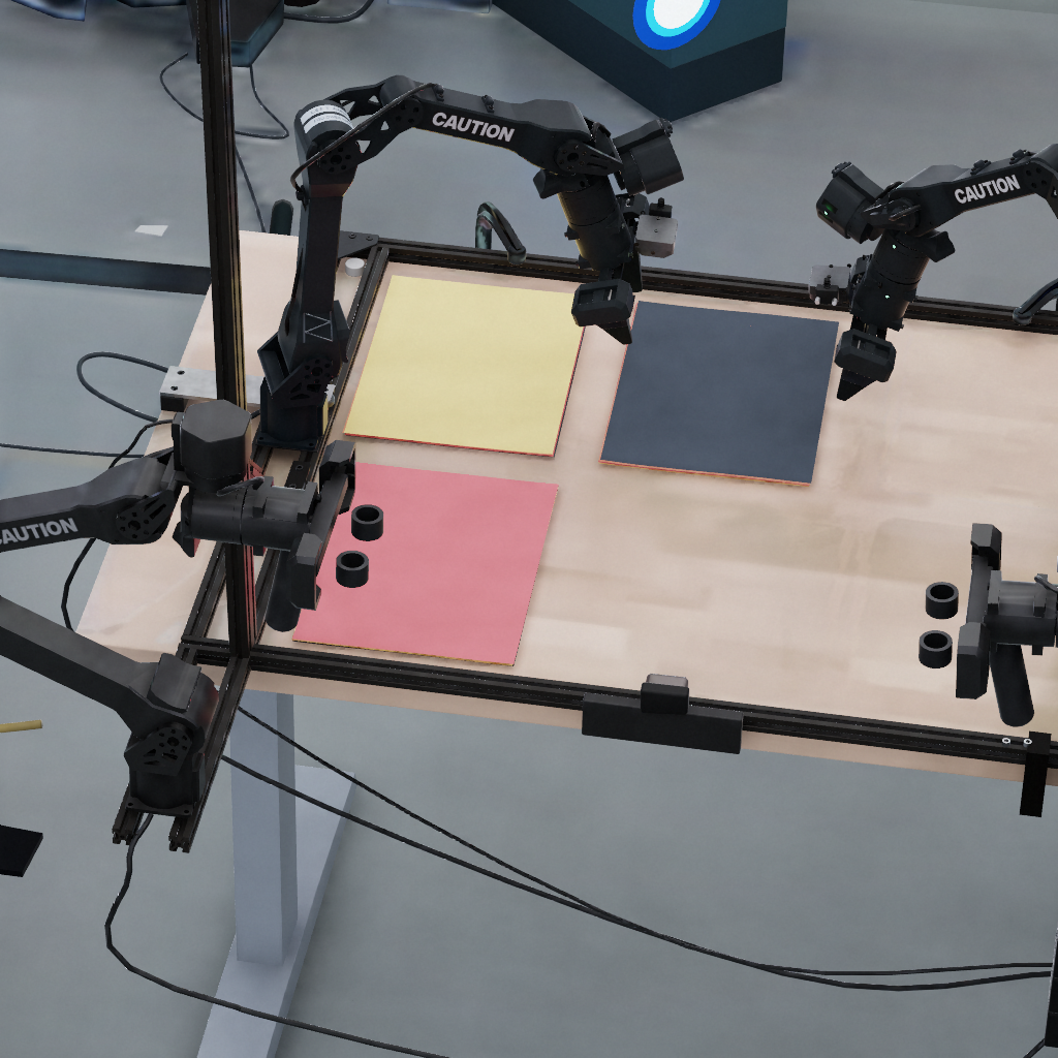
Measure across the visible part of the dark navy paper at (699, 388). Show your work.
Physical span ≈ 22.9 cm
Opposite edges: (618, 380), (825, 402)
Span in the image = √((825 - 618)² + (402 - 380)²) = 208 px
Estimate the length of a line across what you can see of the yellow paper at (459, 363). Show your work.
Physical span ≈ 22.7 cm
Opposite edges: (368, 354), (571, 375)
Span in the image = √((571 - 368)² + (375 - 354)²) = 204 px
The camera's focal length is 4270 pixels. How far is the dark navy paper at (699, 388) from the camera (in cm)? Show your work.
Depth = focal length × physical span / span in the image = 4270 × 22.9 / 208 = 470.1 cm
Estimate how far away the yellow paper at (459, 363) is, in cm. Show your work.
Depth = focal length × physical span / span in the image = 4270 × 22.7 / 204 = 475.1 cm
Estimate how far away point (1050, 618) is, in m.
3.79
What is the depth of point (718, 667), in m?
4.33
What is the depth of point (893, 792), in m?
5.39
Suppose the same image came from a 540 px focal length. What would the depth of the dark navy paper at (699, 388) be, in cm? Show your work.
Depth = focal length × physical span / span in the image = 540 × 22.9 / 208 = 59.5 cm
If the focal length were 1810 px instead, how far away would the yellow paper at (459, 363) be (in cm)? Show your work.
Depth = focal length × physical span / span in the image = 1810 × 22.7 / 204 = 201.4 cm
